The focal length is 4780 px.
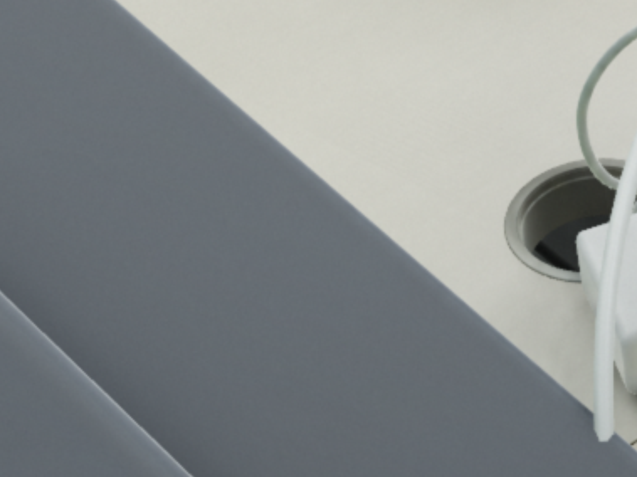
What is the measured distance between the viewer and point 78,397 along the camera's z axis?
1.356 metres

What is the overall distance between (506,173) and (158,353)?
0.483 metres

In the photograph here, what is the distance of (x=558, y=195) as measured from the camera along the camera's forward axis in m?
1.885

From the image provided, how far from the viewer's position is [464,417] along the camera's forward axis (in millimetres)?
1387

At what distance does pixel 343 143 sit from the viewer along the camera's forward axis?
6.272ft

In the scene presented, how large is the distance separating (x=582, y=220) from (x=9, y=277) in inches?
48.51

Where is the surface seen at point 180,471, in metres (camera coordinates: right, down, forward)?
(-0.038, 0.065, 1.334)

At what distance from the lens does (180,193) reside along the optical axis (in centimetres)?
147.4

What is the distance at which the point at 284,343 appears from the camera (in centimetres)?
141.9

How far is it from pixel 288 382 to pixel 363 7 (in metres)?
0.582

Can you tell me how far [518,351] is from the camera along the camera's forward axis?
1406 mm

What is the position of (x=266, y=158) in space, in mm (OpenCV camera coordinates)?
(-16, -25, 1481)

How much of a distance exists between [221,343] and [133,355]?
0.086 feet

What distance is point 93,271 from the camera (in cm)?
145.3

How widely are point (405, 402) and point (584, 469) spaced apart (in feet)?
0.200

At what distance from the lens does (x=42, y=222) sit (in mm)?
1472

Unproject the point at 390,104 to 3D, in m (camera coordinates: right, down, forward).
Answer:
(0.029, -0.054, 1.925)
